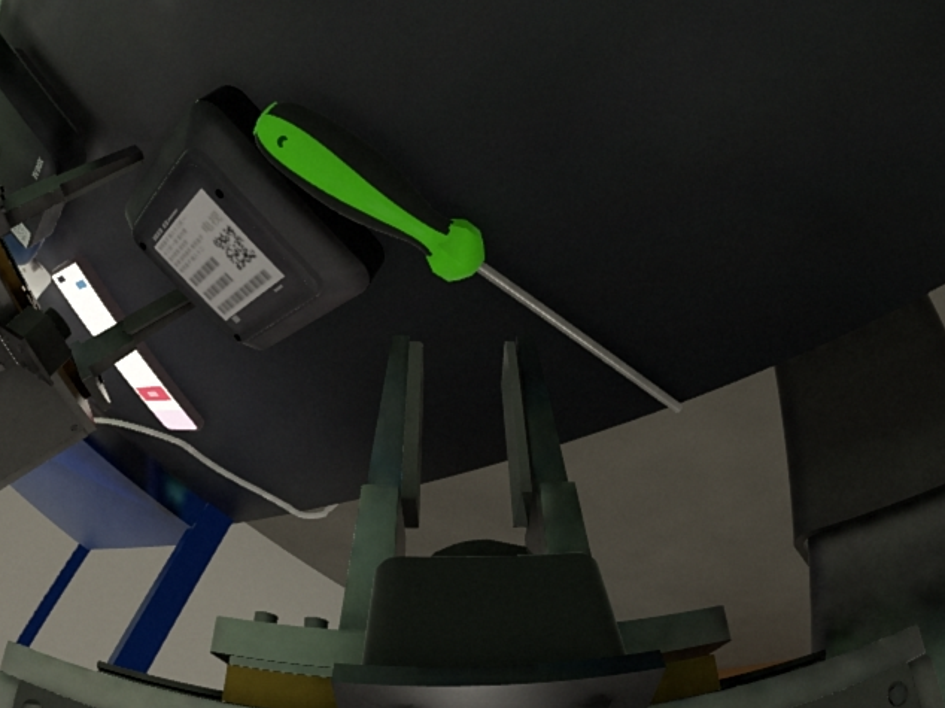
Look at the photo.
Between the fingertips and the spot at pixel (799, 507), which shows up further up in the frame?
The fingertips are further up in the frame.
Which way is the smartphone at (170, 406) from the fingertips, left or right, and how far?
Maybe 22.6 cm to the left.
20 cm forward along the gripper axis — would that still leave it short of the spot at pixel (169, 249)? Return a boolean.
False
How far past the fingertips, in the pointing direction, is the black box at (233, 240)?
Looks like 9.3 cm.
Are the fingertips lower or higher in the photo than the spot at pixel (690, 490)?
In the photo, the fingertips appear higher than the spot at pixel (690, 490).
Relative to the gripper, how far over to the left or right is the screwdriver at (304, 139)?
It comes to 5.5 cm to the left.
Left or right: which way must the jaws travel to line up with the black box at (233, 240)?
I'd say left.
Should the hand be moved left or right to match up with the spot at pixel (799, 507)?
That's right.
